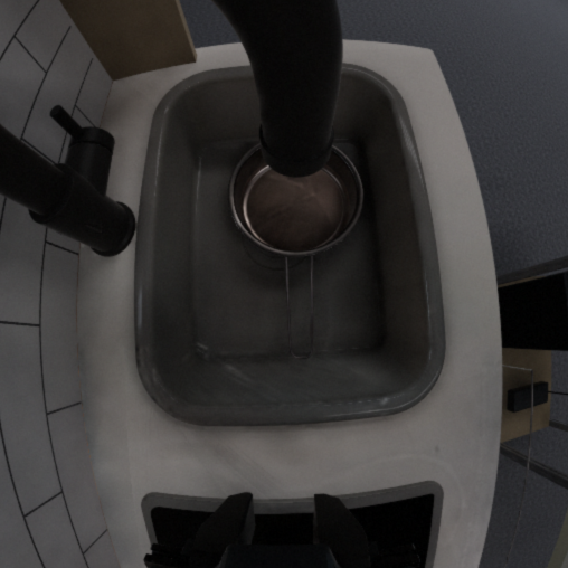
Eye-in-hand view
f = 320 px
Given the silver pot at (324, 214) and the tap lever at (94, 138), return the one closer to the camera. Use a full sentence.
Between the silver pot at (324, 214) and the tap lever at (94, 138), the one closer to the camera is the tap lever.
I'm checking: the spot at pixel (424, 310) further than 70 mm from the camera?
yes
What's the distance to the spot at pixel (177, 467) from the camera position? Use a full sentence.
Seen from the camera, the spot at pixel (177, 467) lies at a depth of 165 mm.
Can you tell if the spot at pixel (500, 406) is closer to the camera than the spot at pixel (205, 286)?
yes
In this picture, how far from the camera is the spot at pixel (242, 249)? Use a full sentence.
The scene depth at the spot at pixel (242, 249) is 248 mm.
